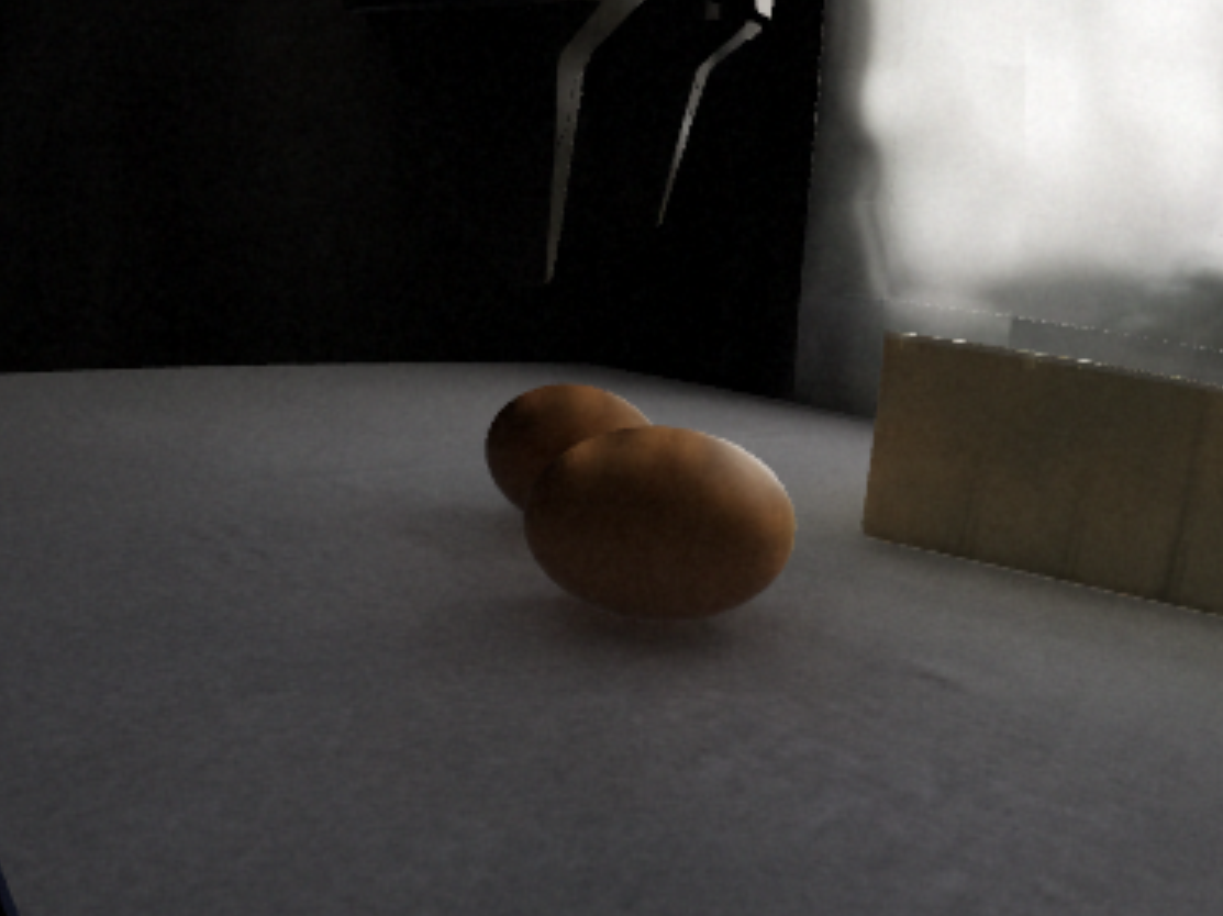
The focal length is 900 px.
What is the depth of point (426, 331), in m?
1.060
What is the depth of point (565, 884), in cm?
10.5
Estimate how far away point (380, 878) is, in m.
0.101
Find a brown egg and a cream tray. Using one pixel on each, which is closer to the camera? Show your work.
Brown egg: at (723, 512), depth: about 17.9 cm
Cream tray: at (1191, 459), depth: about 23.2 cm
Comparison: 17.9 < 23.2
Closer to the camera: brown egg
